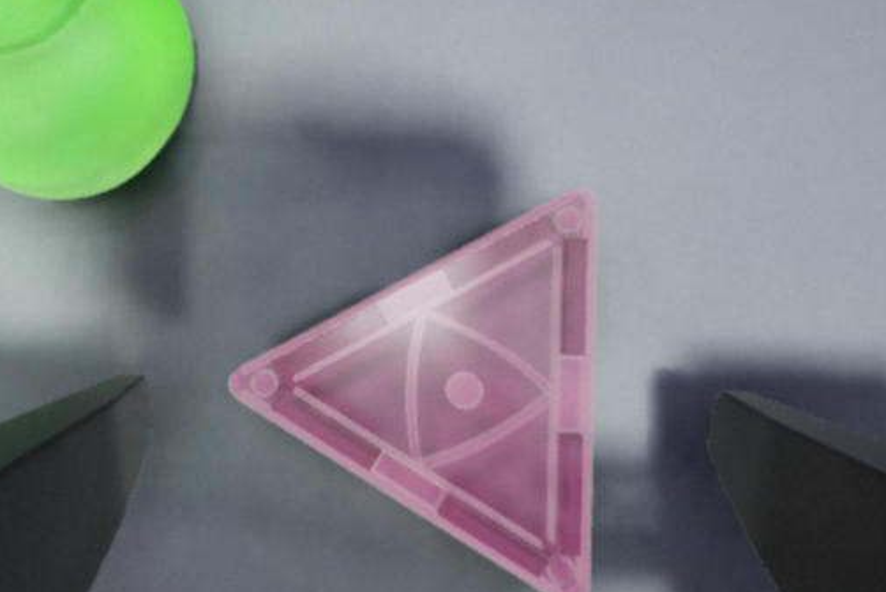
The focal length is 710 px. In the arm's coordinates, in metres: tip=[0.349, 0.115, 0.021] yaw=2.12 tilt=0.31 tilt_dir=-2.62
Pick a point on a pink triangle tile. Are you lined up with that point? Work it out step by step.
Pink triangle tile: at (488, 460)
Going straight down, the gripper lands at: (420, 400)
Error right in the picture ≈ 0.013 m
Error up in the picture ≈ -0.010 m
Picture right, in the arm's axes = (cos(yaw), sin(yaw)) = (cos(2.12), sin(2.12)) = (-0.522, 0.853)
Picture up, in the arm's axes = (-sin(yaw), cos(yaw)) = (-0.853, -0.522)
Move = error right × picture right + error up × picture up = 0.013 × (-0.522, 0.853) + (-0.010) × (-0.853, -0.522) = (0.002, 0.016) m
Target = tip + move = (0.349, 0.115) + (0.002, 0.016) = (0.351, 0.131) m
Distance to move = √(0.002² + 0.016²) = 0.016 m
Lined up (within 0.02 m)? 0.016 < 0.02, so yes
